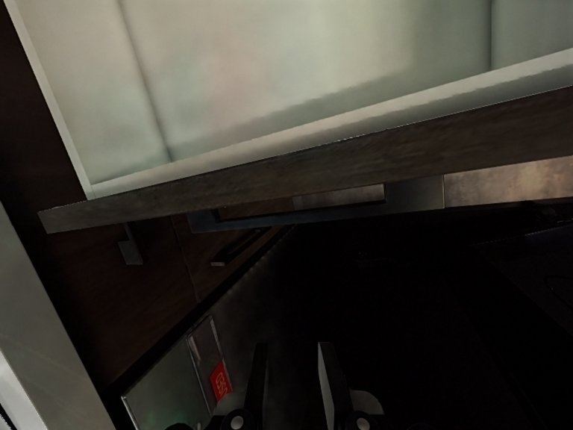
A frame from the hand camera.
> So which is further, the point at (537, 307) or the point at (57, 53)?
point at (537, 307)
> So which is further, the point at (468, 324) or the point at (32, 366)?
point at (468, 324)
> So which is further, the point at (550, 192) or the point at (501, 163)?
point at (550, 192)
> i need the depth for the point at (438, 344)
I need it in centimeters.
92.5
> how far between the point at (468, 324) and the point at (438, 344)
I need it in centimeters.
15.8
